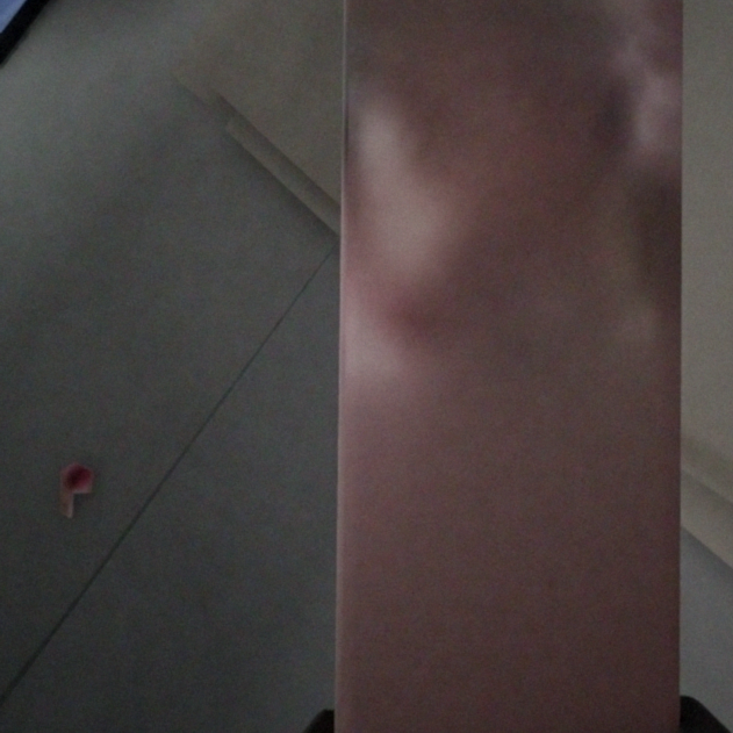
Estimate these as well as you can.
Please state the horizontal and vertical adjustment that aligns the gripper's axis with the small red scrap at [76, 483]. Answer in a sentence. The in-plane displacement from the gripper axis to the small red scrap at [76, 483] amounts to 13.3 centimeters left and 10.3 centimeters down.
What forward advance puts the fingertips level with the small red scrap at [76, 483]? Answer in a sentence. The gripper's remaining advance to be level with the small red scrap at [76, 483] is 22.0 centimeters.
